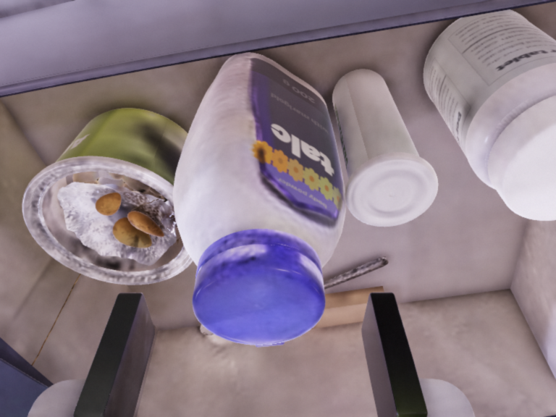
<question>Estimate the distance that separates the metal utensil at (376, 263) and the almond at (140, 224). No need to be exact. Answer in a sentence.</question>
<answer>The distance of the metal utensil at (376, 263) from the almond at (140, 224) is about 18cm.</answer>
<question>Compare the metal utensil at (376, 263) with the almond at (140, 224): which one is closer to the camera? Answer in a sentence.</question>
<answer>Of the metal utensil at (376, 263) and the almond at (140, 224), the camera is closer to the almond.</answer>
<question>which of the spot at (12, 262) and the spot at (465, 32) does the camera see from farther away
Answer in a sentence.</question>
<answer>As for the spot at (12, 262) and the spot at (465, 32), the farther away is the spot at (12, 262).</answer>
<question>Measure how much further back the spot at (427, 98) is relative to the spot at (421, 205). No need to be exact. Answer in a sentence.</question>
<answer>With the spot at (421, 205) set to zero depth, the spot at (427, 98) sits at 6cm.</answer>
<question>How far away from the viewer does the spot at (384, 155) sit? No need to be exact. Tell me briefly.</question>
<answer>From the lens, the spot at (384, 155) is about 15cm away.</answer>
<question>I want to know how far the spot at (291, 399) is from the camera. No need to be exact. Tell me briefly.</question>
<answer>The depth of the spot at (291, 399) is 31cm.</answer>
